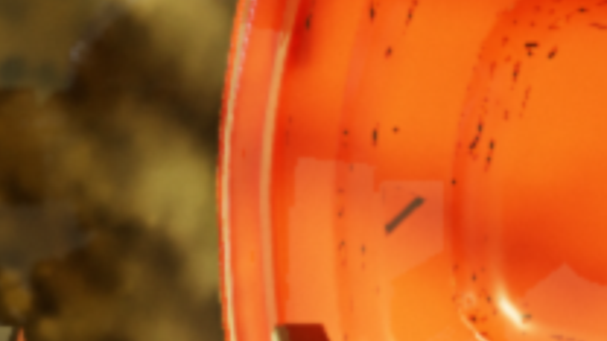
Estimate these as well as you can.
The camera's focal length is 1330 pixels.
The distance between the lens and the spot at (74, 333) is 251 millimeters.
The distance between the lens and the spot at (202, 173) is 248 millimeters.
The distance between the lens and the spot at (176, 27) is 243 millimeters.
The distance between the lens and the spot at (141, 237) is 249 millimeters.
